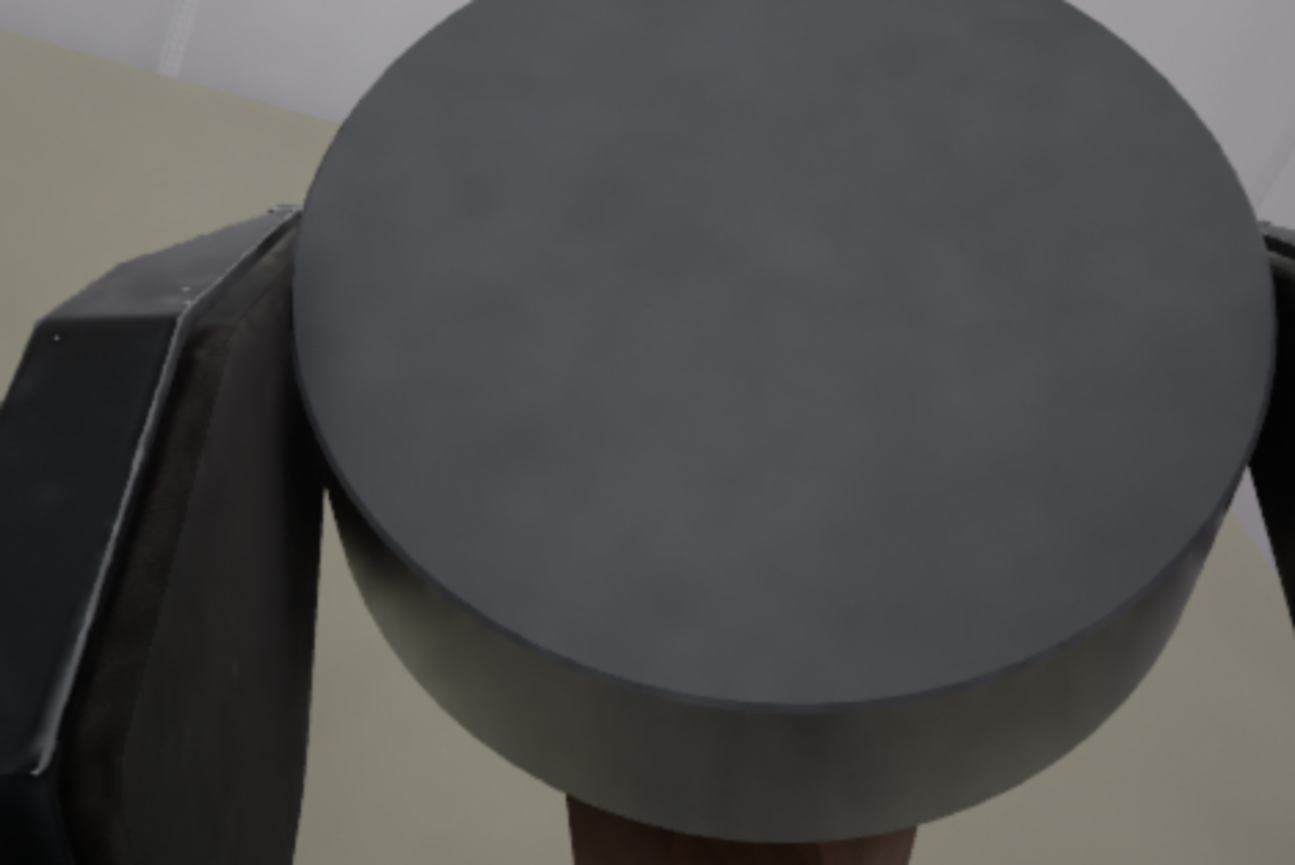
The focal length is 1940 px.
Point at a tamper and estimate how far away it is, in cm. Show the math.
Pixel: (617, 393)
Opposite edges: (397, 655), (1167, 77)
Span in pixels = sqrt((1167 - 397)^2 + (655 - 77)^2) = 963 px
Actual span: about 4.9 cm
Distance from the camera = focal length * actual span / span in pixels = 1940 * 4.9 / 963 = 9.9 cm
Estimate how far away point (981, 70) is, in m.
0.102
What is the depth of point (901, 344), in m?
0.092
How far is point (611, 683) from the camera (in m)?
0.082
